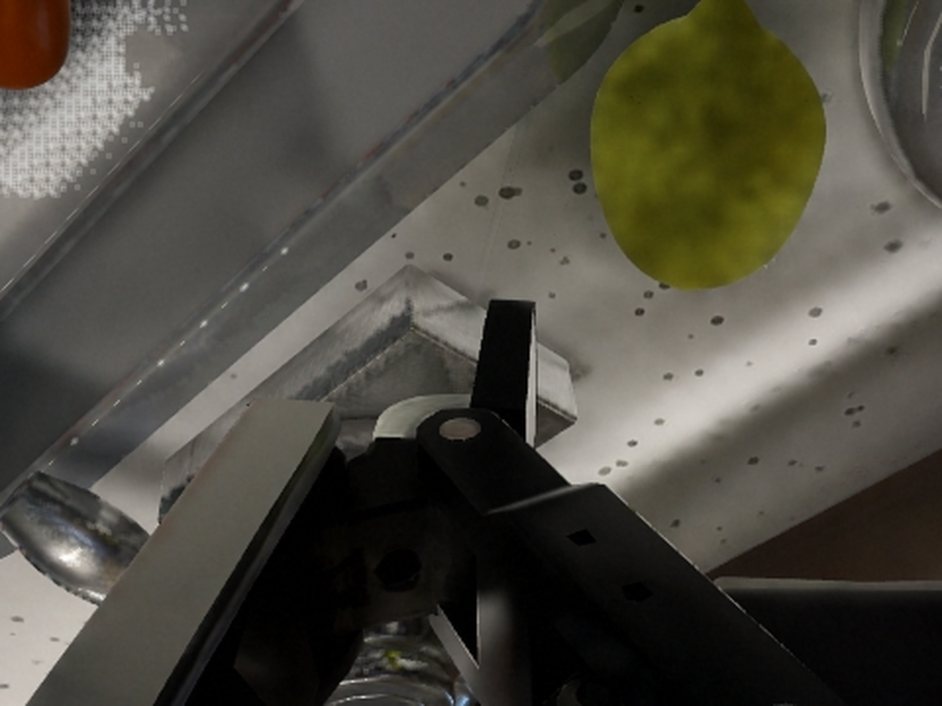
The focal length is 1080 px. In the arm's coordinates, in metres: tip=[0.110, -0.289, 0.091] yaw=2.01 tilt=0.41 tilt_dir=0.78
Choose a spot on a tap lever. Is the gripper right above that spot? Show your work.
Tap lever: at (67, 524)
Spot straight below the gripper: (730, 265)
Offset right in the picture ≈ -0.134 m
Offset up in the picture ≈ -0.069 m
Picture right, in the arm's axes = (cos(yaw), sin(yaw)) = (cos(2.01), sin(2.01)) = (-0.425, 0.905)
Picture up, in the arm's axes = (-sin(yaw), cos(yaw)) = (-0.905, -0.425)
Move = offset right * picture right + offset up * picture up = -0.134 * (-0.425, 0.905) + (-0.069) * (-0.905, -0.425) = (0.119, -0.092) m
Goal = tip + move = (0.110, -0.289) + (0.119, -0.092) = (0.229, -0.381) m
Distance to move = sqrt(0.119^2 + (-0.092)^2) = 0.150 m
Lined up (within 0.02 m)? 0.150 >= 0.02, so no
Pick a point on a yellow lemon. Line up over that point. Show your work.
Yellow lemon: at (713, 212)
Spot straight below the gripper: (730, 265)
Offset right in the picture ≈ -0.004 m
Offset up in the picture ≈ 0.013 m
Picture right, in the arm's axes = (cos(yaw), sin(yaw)) = (cos(2.01), sin(2.01)) = (-0.425, 0.905)
Picture up, in the arm's axes = (-sin(yaw), cos(yaw)) = (-0.905, -0.425)
Move = offset right * picture right + offset up * picture up = -0.004 * (-0.425, 0.905) + 0.013 * (-0.905, -0.425) = (-0.010, -0.009) m
Goal = tip + move = (0.110, -0.289) + (-0.010, -0.009) = (0.100, -0.298) m
Distance to move = sqrt((-0.010)^2 + (-0.009)^2) = 0.013 m
Lined up already (within 0.02 m)? 0.013 < 0.02, so yes
